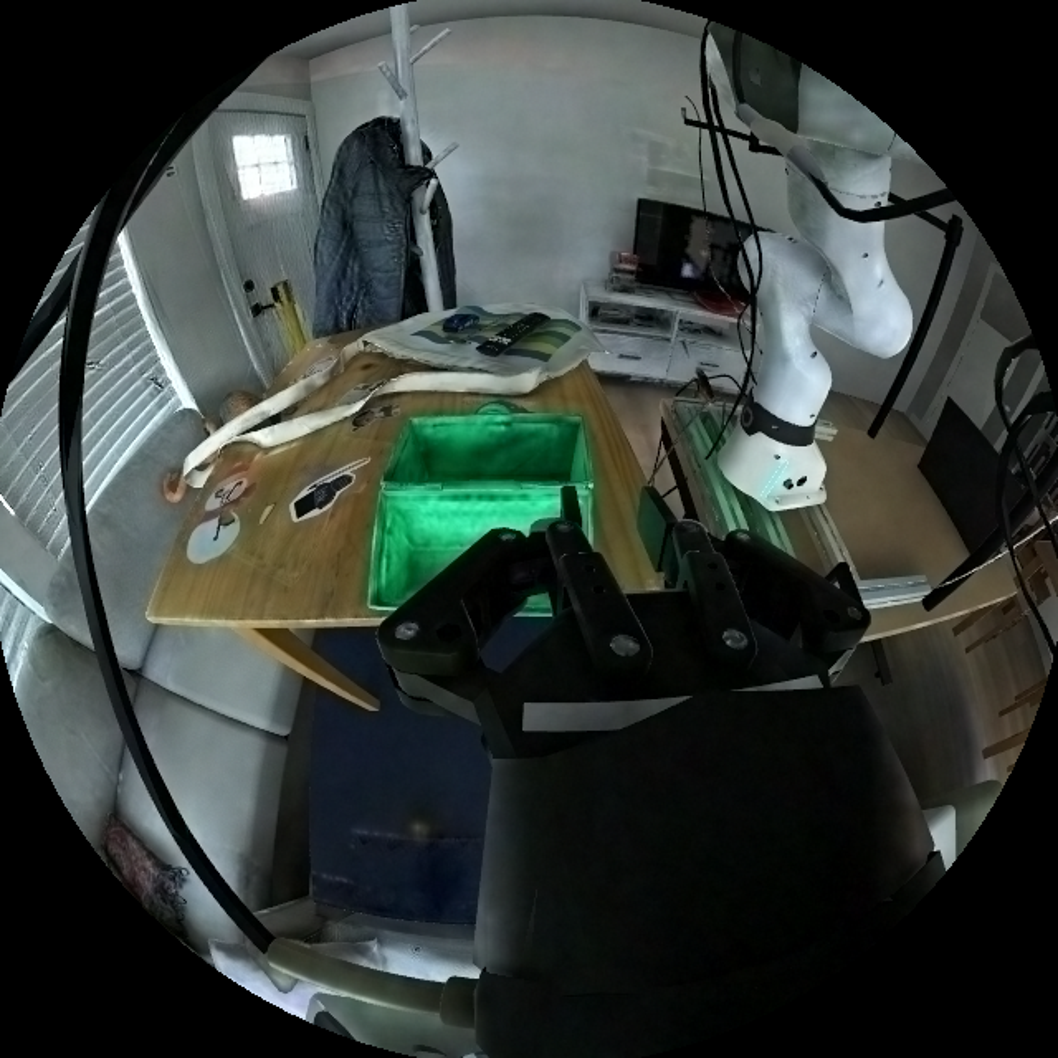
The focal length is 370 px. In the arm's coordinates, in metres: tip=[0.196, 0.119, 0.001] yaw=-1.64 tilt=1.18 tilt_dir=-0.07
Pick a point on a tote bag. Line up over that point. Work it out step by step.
Tote bag: pixel (519, 364)
Where the gripper would land: (592, 572)
Offset right in the picture ≈ -0.059 m
Offset up in the picture ≈ 0.328 m
Picture right, in the arm's axes = (cos(yaw), sin(yaw)) = (cos(-1.64), sin(-1.64)) = (-0.069, -0.998)
Picture up, in the arm's axes = (-sin(yaw), cos(yaw)) = (0.998, -0.069)
Move = offset right × picture right + offset up × picture up = -0.059 × (-0.069, -0.998) + 0.328 × (0.998, -0.069) = (0.331, 0.036) m
Goal = tip + move = (0.196, 0.119) + (0.331, 0.036) = (0.527, 0.155) m
Distance to move = √(0.331² + 0.036²) = 0.333 m
Lined up before the move (within 0.02 m)? 0.333 ≥ 0.02, so no
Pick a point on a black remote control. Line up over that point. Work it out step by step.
Black remote control: pixel (509, 341)
Where the gripper would land: (592, 572)
Offset right in the picture ≈ -0.075 m
Offset up in the picture ≈ 0.377 m
Picture right, in the arm's axes = (cos(yaw), sin(yaw)) = (cos(-1.64), sin(-1.64)) = (-0.069, -0.998)
Picture up, in the arm's axes = (-sin(yaw), cos(yaw)) = (0.998, -0.069)
Move = offset right × picture right + offset up × picture up = -0.075 × (-0.069, -0.998) + 0.377 × (0.998, -0.069) = (0.381, 0.049) m
Goal = tip + move = (0.196, 0.119) + (0.381, 0.049) = (0.577, 0.168) m
Distance to move = √(0.381² + 0.049²) = 0.384 m
Lined up before the move (within 0.02 m)? 0.384 ≥ 0.02, so no
